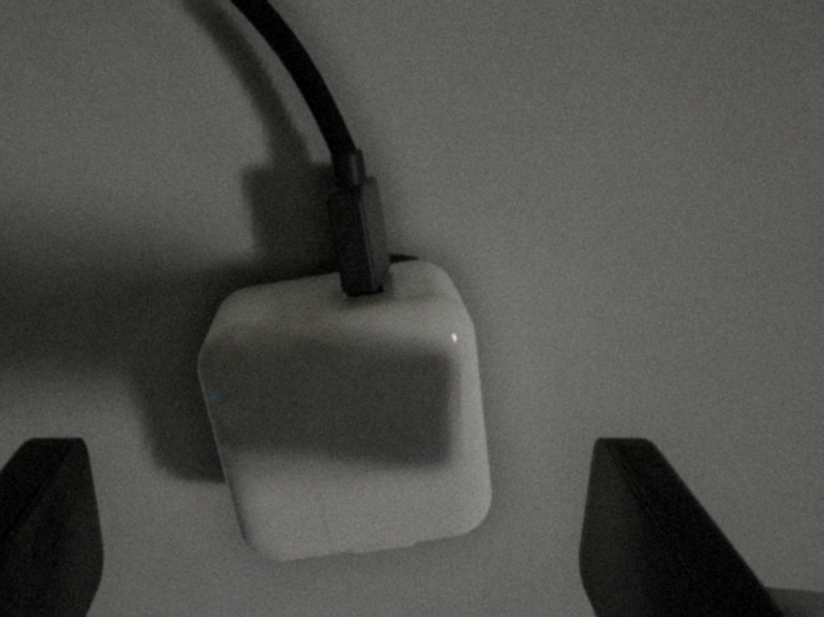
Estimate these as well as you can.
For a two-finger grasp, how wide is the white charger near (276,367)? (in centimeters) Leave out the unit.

4.4

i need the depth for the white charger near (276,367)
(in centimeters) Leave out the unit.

11.7

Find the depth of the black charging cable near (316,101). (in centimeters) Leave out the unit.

11.4

